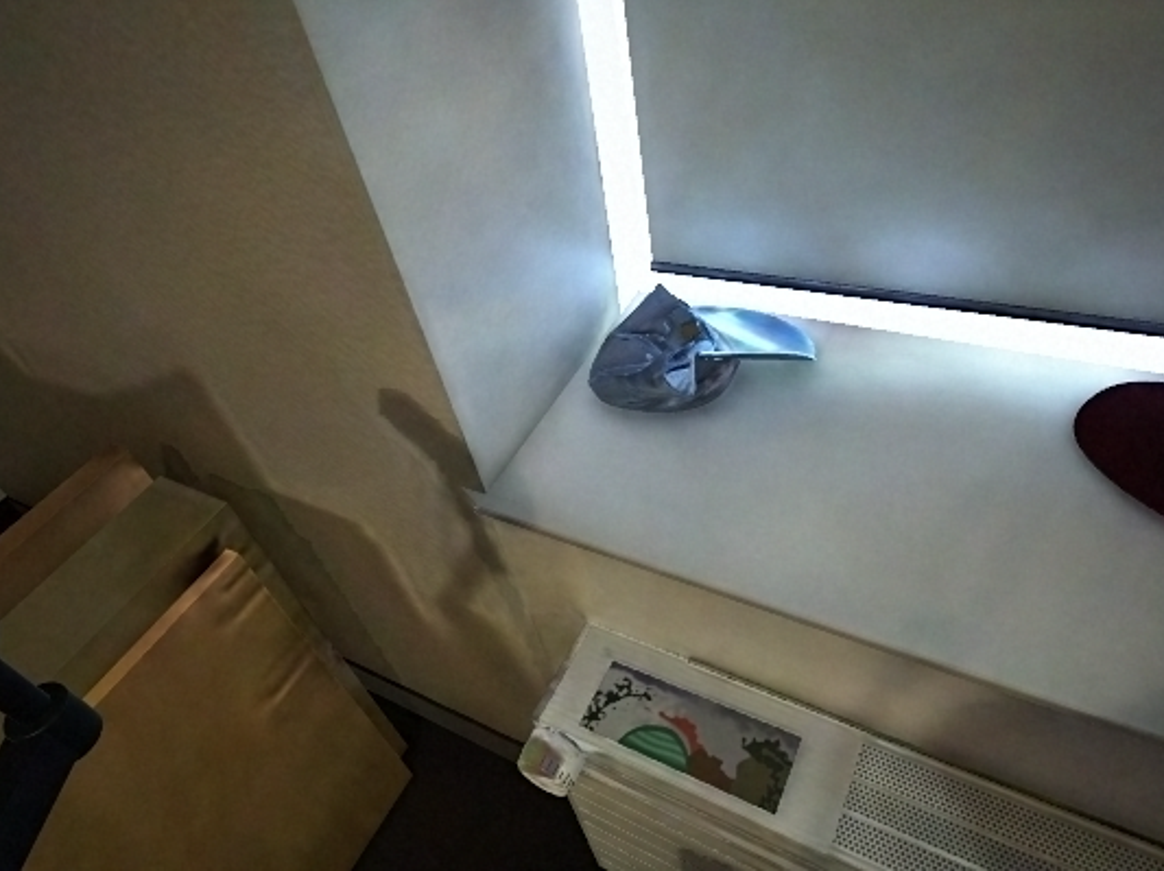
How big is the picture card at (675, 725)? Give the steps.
True size ≈ 19.8 cm
Edge pixels: (596, 690), (788, 776)
Size in pixels = √((788 − 596)² + (776 − 690)²) = 210 px
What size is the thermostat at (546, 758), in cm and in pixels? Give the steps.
True size ≈ 5.9 cm
Edge pixels: (524, 747), (578, 774)
Size in pixels = √((578 − 524)² + (774 − 747)²) = 60 px
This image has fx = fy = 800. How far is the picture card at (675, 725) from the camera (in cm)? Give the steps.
Distance from the camera = focal length × true size ÷ size in pixels = 800 × 19.8 ÷ 210 = 75.4 cm
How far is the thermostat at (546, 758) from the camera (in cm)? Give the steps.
Distance from the camera = focal length × true size ÷ size in pixels = 800 × 5.9 ÷ 60 = 78.7 cm
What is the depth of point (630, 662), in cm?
82.4
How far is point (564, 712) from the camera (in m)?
0.80
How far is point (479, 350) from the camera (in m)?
0.73
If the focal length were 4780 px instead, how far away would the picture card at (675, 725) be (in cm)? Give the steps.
Distance from the camera = focal length × true size ÷ size in pixels = 4780 × 19.8 ÷ 210 = 450.7 cm
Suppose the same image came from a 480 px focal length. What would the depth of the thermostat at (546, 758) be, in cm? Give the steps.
Distance from the camera = focal length × true size ÷ size in pixels = 480 × 5.9 ÷ 60 = 47.2 cm
